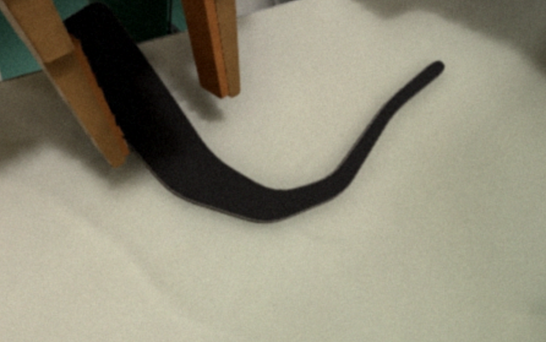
The range from the camera to the point at <329, 123> is 145 millimeters.
Along the camera's viewing axis, the point at <213, 260> is 111 millimeters out.
The point at <310, 245> lies at roughly 124 millimeters from the camera.
